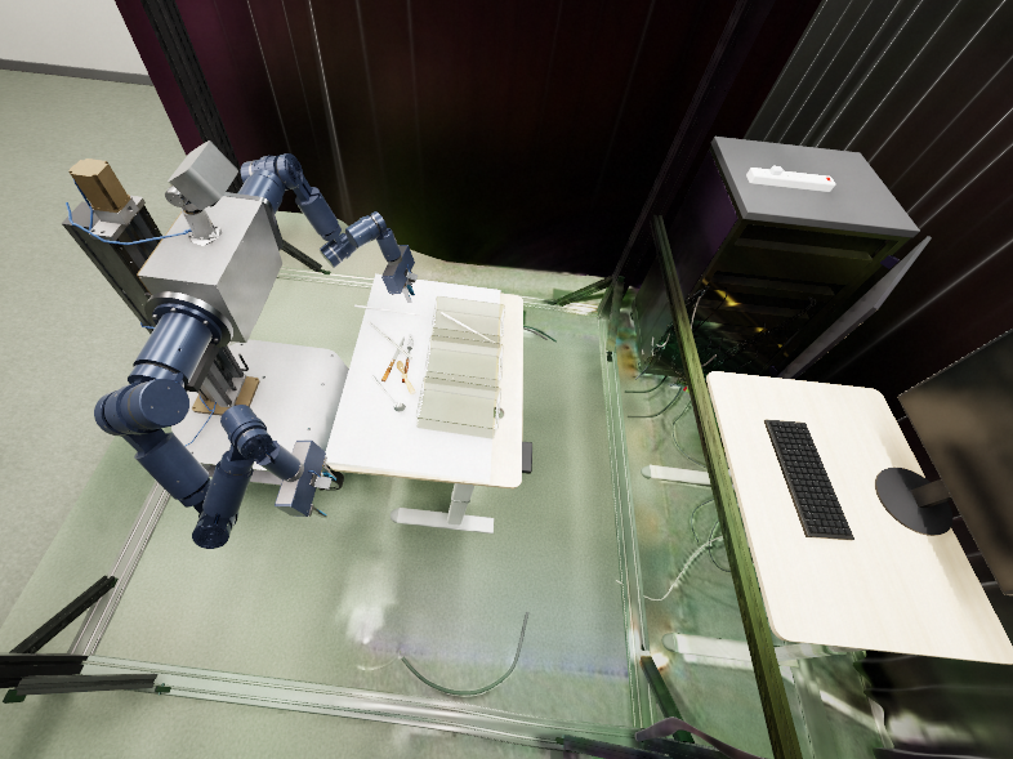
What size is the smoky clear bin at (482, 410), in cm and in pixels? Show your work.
Actual size ≈ 27.0 cm
Edges: (419, 401), (499, 413)
Size in the image = √((499 - 419)² + (413 - 401)²) = 81 px
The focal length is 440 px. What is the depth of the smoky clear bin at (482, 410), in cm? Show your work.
Depth = focal length × actual size / size in the image = 440 × 27.0 / 81 = 146.7 cm
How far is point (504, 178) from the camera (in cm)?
227.6
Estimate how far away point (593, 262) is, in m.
2.733
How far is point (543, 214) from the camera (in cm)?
243.1
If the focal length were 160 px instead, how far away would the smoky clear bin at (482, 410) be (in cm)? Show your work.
Depth = focal length × actual size / size in the image = 160 × 27.0 / 81 = 53.3 cm
